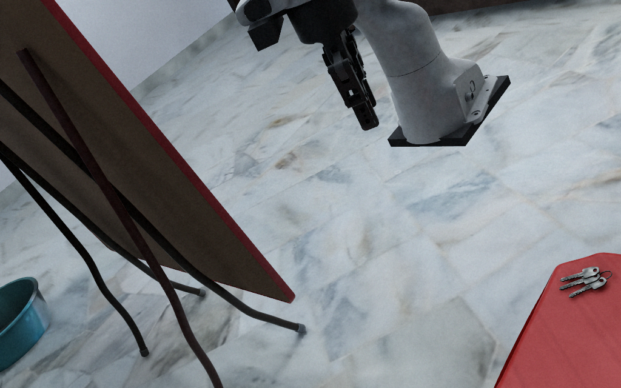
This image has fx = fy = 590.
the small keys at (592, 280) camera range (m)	0.69
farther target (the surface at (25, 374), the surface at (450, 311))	surface at (25, 374)
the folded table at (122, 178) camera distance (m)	1.28
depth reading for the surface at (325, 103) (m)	2.69
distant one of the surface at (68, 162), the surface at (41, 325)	surface at (41, 325)
